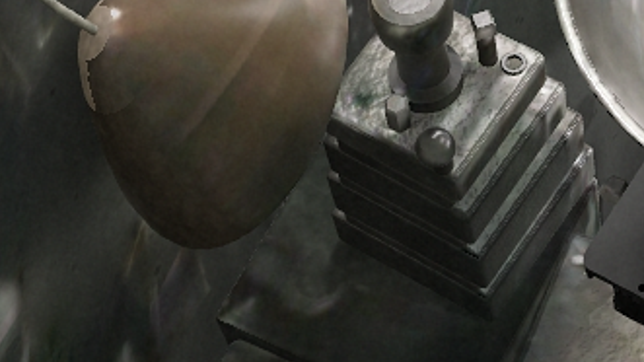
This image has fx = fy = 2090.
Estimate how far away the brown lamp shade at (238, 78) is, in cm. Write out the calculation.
Actual span: about 12.4 cm
Opposite edges: (101, 147), (347, 24)
Apparent span = sqrt((347 - 101)^2 + (147 - 24)^2) = 275 px
Distance from the camera = focal length * actual span / apparent span = 2090 * 12.4 / 275 = 94.2 cm
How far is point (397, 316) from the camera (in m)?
1.059
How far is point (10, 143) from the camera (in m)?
0.935
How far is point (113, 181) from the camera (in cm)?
104.1
